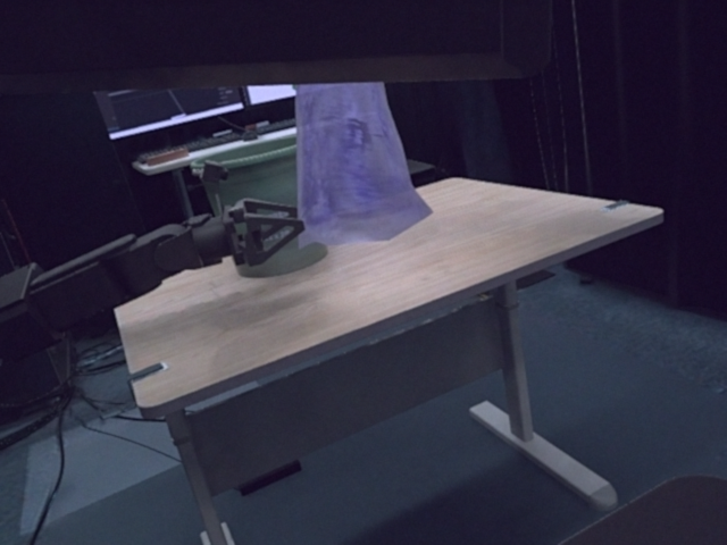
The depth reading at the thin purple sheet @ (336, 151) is eighty-five centimetres.
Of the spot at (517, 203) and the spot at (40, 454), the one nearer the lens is the spot at (517, 203).
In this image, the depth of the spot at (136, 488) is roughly one hundred sixty-four centimetres.
